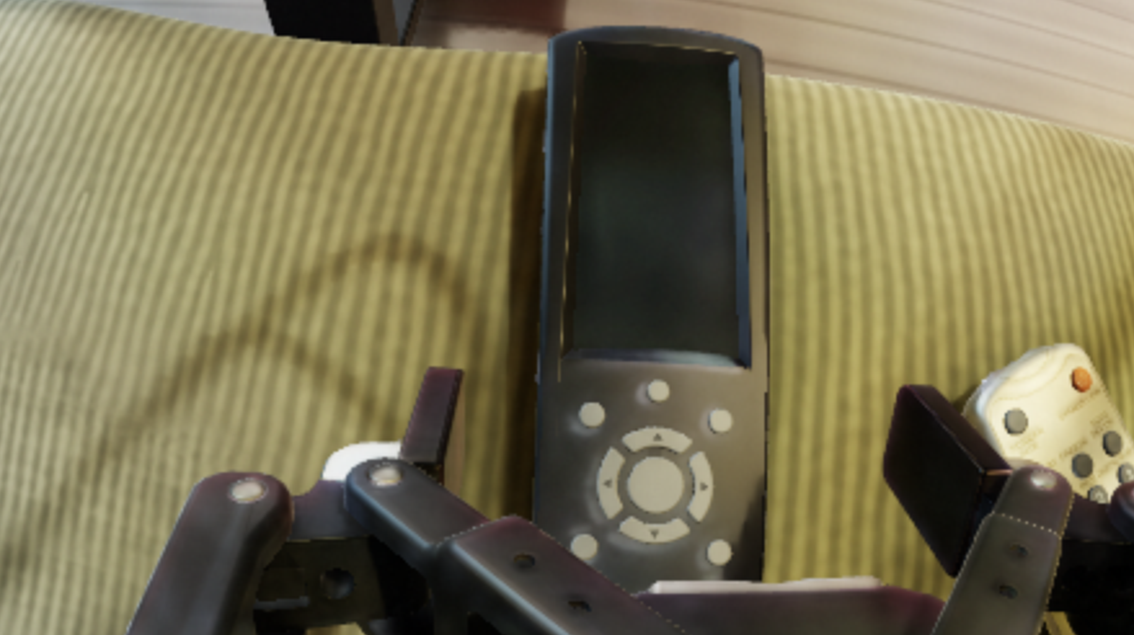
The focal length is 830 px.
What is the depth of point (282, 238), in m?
0.23
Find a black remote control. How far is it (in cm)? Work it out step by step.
Location: (634, 349)
Edges: (540, 306), (769, 313)
Apparent span = sqrt((769 - 540)**2 + (313 - 306)**2) = 229 px
Real span ~ 5.7 cm
Distance from the camera = focal length * real span / apparent span = 830 * 5.7 / 229 = 20.7 cm
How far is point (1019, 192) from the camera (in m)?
0.25
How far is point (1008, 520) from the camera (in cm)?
9.5
